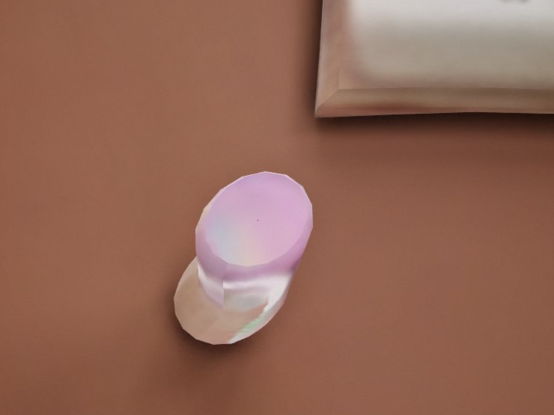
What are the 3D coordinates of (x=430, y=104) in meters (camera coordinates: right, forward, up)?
(0.032, 0.648, 0.022)

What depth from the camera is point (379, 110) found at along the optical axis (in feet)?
2.132

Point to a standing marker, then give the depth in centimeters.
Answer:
(227,283), 58.0 centimeters

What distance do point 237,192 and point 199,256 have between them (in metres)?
0.014

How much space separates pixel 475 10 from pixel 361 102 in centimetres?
3.1

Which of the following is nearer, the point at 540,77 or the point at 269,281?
the point at 269,281

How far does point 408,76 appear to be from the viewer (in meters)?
0.645

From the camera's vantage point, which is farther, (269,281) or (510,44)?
(510,44)

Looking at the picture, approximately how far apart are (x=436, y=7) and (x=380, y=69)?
0.018m

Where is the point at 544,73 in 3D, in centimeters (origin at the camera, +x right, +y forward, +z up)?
(5.6, 64.5, 2.8)

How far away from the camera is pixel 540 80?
64.5cm

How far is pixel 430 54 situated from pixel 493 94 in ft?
0.052

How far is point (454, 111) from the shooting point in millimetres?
651

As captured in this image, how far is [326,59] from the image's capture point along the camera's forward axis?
25.55 inches

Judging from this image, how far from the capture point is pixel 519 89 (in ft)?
2.114

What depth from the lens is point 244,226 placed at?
57.8 cm

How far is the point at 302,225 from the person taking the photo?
1.898 ft

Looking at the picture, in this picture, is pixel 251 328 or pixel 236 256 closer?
pixel 236 256
